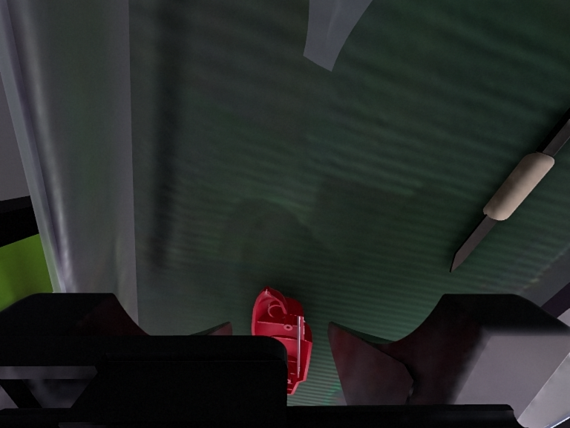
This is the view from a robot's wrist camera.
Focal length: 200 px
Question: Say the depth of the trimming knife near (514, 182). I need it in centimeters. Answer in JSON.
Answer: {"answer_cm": 10.9}

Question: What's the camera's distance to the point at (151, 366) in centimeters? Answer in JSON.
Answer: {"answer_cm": 3.2}

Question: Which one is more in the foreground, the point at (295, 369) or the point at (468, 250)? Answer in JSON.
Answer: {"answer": "point at (468, 250)"}

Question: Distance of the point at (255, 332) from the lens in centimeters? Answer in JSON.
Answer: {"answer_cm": 14.2}

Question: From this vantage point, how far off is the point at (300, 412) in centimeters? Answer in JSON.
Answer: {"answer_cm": 3.1}

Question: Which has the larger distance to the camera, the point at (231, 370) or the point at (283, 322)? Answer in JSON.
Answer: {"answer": "point at (283, 322)"}

